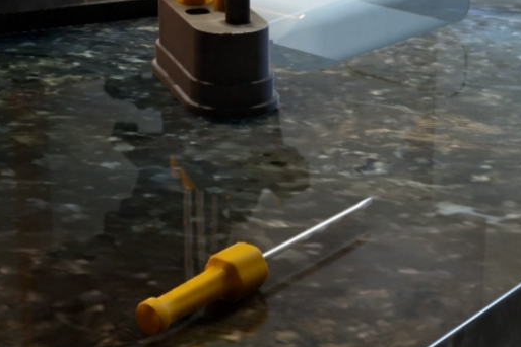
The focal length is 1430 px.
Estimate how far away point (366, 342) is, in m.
0.48
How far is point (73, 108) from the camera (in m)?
0.70
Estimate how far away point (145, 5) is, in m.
0.86
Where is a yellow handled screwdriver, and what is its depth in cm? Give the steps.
Position in the image: (245, 260)
Edge pixels: (244, 242), (264, 279)
Apparent span = √((264 − 244)² + (279 − 242)²) = 42 px
True span ≈ 1.5 cm
Depth = focal length × true span / apparent span = 1430 × 1.5 / 42 = 51.1 cm
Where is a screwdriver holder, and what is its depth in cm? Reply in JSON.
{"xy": [241, 87], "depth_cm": 69.0}
